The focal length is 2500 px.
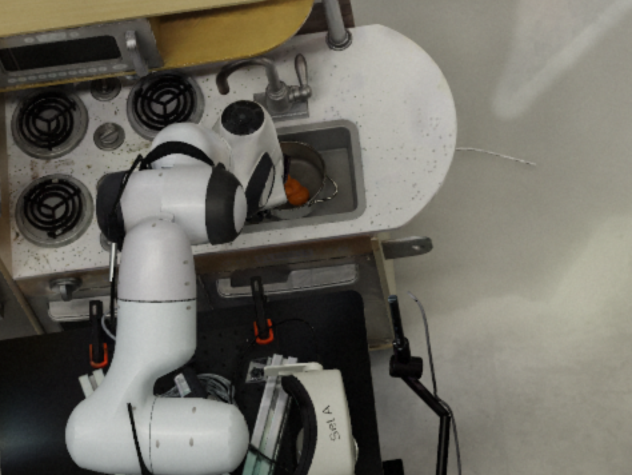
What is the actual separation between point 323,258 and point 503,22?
0.888m

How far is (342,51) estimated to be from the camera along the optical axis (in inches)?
169.01

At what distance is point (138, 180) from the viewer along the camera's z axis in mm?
3521

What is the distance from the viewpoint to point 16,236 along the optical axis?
4.223m

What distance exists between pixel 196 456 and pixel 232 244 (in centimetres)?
79.4

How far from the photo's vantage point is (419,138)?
4.212m

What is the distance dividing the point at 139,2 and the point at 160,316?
2.193 ft

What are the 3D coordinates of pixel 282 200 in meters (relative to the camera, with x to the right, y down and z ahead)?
(-0.054, -0.059, 4.002)

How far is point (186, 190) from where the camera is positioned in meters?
3.497

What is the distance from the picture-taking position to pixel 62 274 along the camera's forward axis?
4198 mm

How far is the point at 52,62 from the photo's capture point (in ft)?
13.159

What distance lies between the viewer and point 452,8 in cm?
494.3

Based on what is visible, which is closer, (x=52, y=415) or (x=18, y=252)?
(x=52, y=415)

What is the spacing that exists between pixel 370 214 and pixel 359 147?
0.407 feet

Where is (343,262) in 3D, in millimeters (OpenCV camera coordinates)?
(47, 42, 4270)

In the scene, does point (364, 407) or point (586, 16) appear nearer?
point (364, 407)

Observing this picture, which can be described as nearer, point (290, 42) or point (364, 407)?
point (364, 407)
